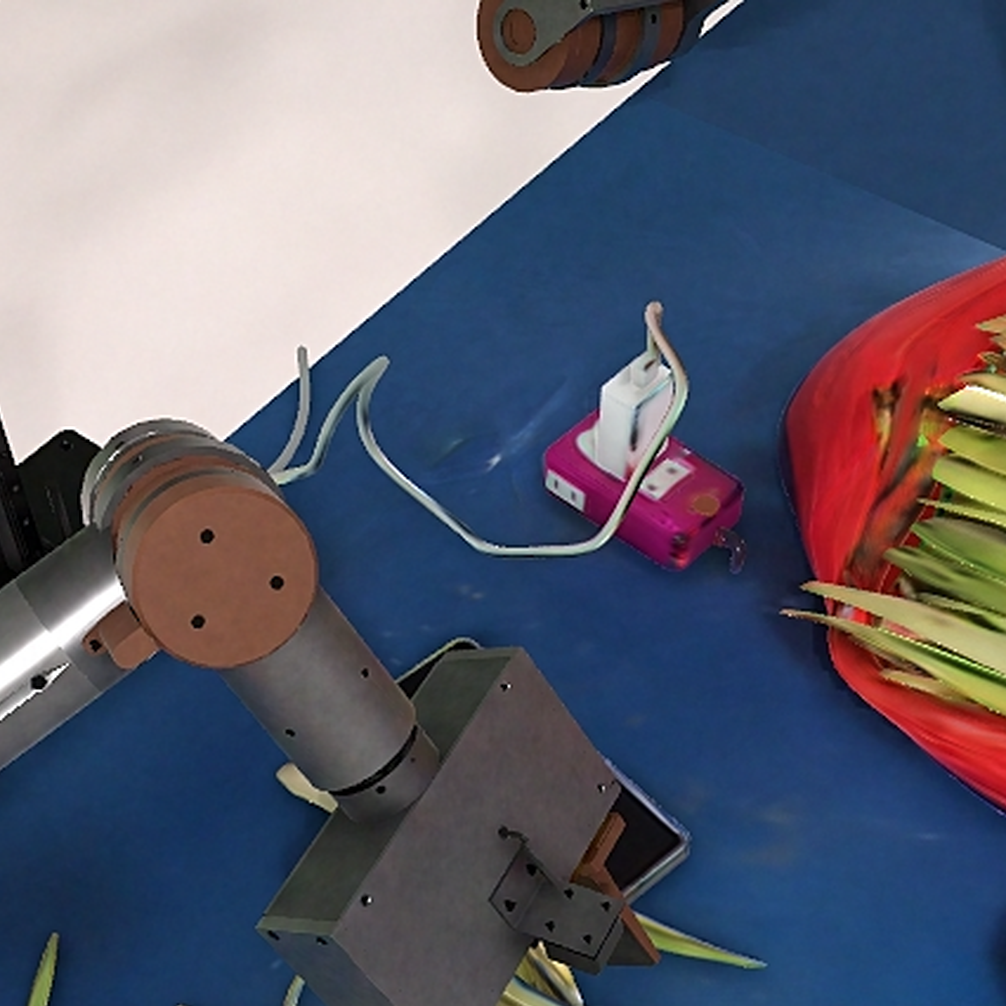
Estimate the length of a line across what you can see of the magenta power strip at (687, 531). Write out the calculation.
True span ~ 6.4 cm
Endpoints: (665, 568), (724, 470)
Apparent span = sqrt((724 - 665)**2 + (568 - 470)**2) = 114 px
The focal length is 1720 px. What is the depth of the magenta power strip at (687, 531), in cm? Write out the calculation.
Depth = focal length * true span / apparent span = 1720 * 6.4 / 114 = 96.6 cm
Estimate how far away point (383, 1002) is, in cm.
61.8
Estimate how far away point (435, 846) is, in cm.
63.4
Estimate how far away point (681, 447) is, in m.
0.945
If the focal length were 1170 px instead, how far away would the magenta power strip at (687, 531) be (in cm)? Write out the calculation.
Depth = focal length * true span / apparent span = 1170 * 6.4 / 114 = 65.7 cm
